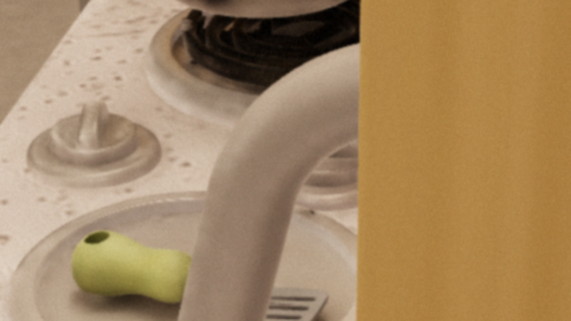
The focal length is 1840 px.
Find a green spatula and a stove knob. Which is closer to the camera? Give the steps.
Green spatula: pixel (99, 252), depth: about 62.4 cm
Stove knob: pixel (96, 141), depth: about 72.0 cm
Depths: 62.4 < 72.0
Closer: green spatula
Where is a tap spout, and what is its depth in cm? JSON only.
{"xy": [225, 261], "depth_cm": 38.2}
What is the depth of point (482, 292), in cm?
14.1
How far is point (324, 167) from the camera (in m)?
0.707
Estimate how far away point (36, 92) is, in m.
0.794
